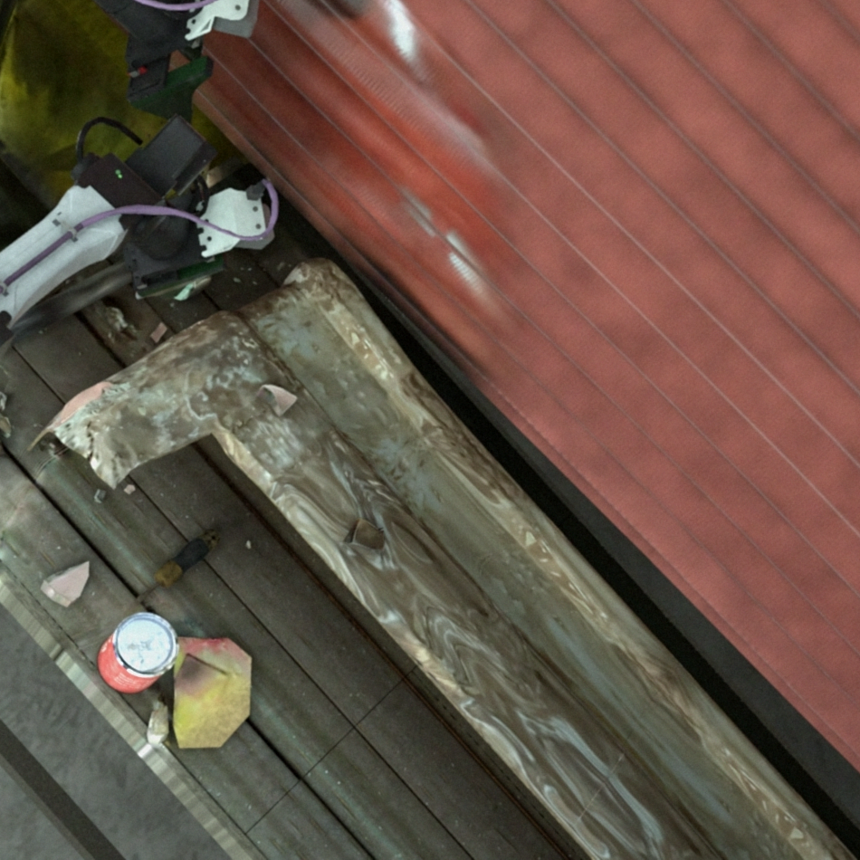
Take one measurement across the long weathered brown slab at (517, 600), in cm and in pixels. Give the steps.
True size ≈ 92.1 cm
Edge pixels: (162, 343), (823, 822)
Size in the image = √((823 − 162)² + (822 − 343)²) = 816 px
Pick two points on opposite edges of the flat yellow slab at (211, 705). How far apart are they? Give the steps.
True size ≈ 12.2 cm
Edge pixels: (211, 746), (213, 638)
Size in the image = √((213 − 211)² + (746 − 638)²) = 108 px
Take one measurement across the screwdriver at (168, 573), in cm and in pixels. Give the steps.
True size ≈ 12.6 cm
Edge pixels: (137, 602), (217, 531)
Size in the image = √((217 − 137)² + (602 − 531)²) = 107 px
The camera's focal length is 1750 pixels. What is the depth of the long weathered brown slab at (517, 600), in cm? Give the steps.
Distance from the camera = focal length × true size / size in the image = 1750 × 92.1 / 816 = 197.5 cm
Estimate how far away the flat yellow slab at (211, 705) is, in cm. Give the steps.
Distance from the camera = focal length × true size / size in the image = 1750 × 12.2 / 108 = 197.7 cm
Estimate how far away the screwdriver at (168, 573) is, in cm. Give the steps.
Distance from the camera = focal length × true size / size in the image = 1750 × 12.6 / 107 = 206.1 cm
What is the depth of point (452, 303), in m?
2.057
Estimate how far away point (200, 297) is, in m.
2.154
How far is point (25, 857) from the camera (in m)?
2.415
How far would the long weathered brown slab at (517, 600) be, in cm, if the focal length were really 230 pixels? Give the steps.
Distance from the camera = focal length × true size / size in the image = 230 × 92.1 / 816 = 26.0 cm
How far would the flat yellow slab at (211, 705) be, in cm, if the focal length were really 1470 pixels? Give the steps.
Distance from the camera = focal length × true size / size in the image = 1470 × 12.2 / 108 = 166.1 cm
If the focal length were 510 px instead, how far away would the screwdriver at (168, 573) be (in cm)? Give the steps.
Distance from the camera = focal length × true size / size in the image = 510 × 12.6 / 107 = 60.1 cm
